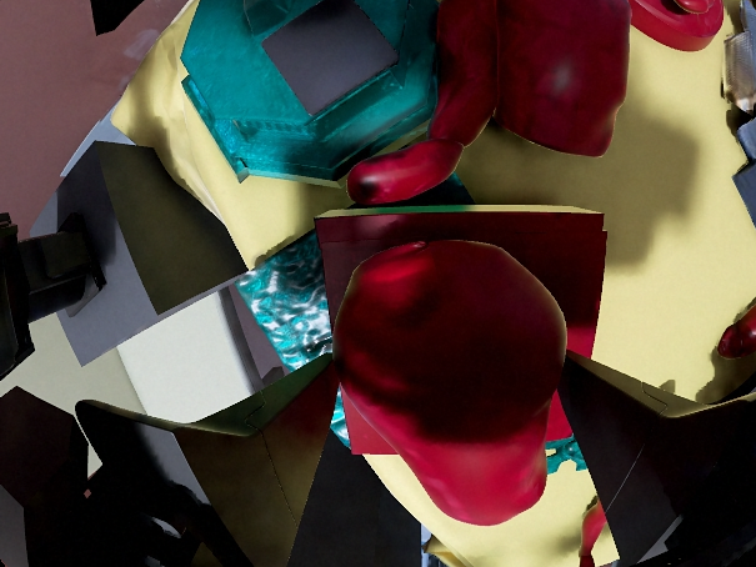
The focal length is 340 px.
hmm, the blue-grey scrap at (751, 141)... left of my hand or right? Right, that's it.
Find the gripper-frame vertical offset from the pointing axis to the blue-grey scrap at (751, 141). It's 4.6 in up.
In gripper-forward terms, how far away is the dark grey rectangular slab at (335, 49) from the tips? 1.1 in ahead.
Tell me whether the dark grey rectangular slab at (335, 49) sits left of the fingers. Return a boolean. True
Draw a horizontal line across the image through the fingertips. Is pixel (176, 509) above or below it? In the image, pixel (176, 509) is below the fingertips.
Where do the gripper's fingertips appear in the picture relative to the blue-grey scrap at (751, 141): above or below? The gripper's fingertips appear below the blue-grey scrap at (751, 141) in the picture.
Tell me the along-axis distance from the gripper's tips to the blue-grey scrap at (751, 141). 2.6 in or so.
